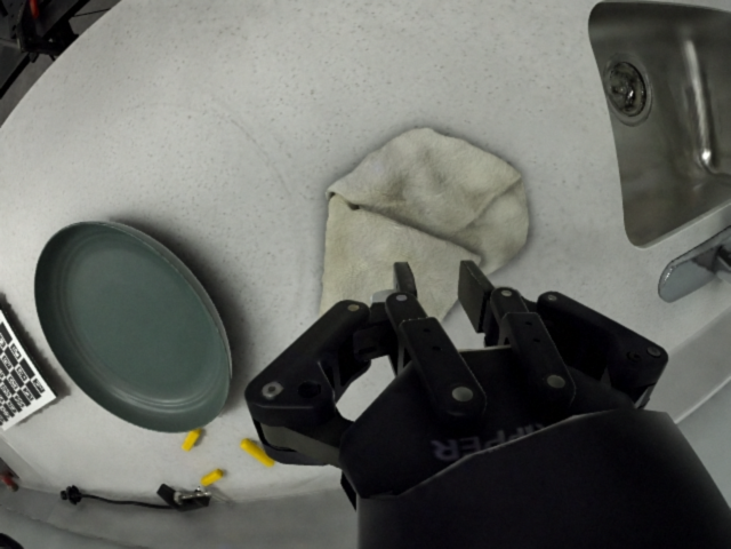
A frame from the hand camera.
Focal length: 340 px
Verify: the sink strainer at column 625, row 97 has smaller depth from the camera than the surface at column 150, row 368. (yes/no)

no

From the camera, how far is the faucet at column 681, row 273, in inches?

11.4 in

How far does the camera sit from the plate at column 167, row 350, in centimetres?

30.7 cm

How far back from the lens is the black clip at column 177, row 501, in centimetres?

40.6 cm

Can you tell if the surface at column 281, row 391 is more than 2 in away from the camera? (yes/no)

yes

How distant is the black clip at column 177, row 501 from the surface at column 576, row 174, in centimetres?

68.9 cm

